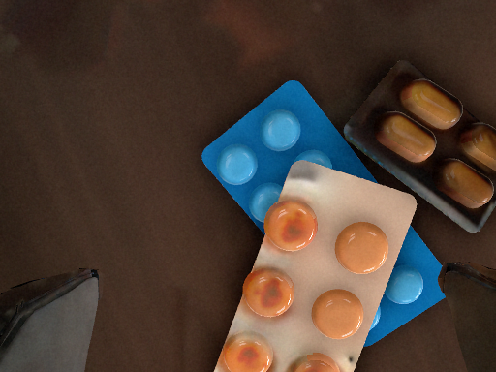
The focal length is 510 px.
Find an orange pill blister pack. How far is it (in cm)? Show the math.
Position in the image: (301, 271)
Edges: (254, 263), (378, 304)
Size in pixels = sqrt((378 - 254)^2 + (304 - 263)^2) = 131 px
Physical size ≈ 4.4 cm
Depth = focal length * physical size / size in pixels = 510 * 4.4 / 131 = 17.1 cm
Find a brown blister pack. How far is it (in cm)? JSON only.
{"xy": [464, 150], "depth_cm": 16.5}
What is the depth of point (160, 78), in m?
0.168
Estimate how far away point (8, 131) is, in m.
0.170
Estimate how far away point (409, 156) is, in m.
0.158
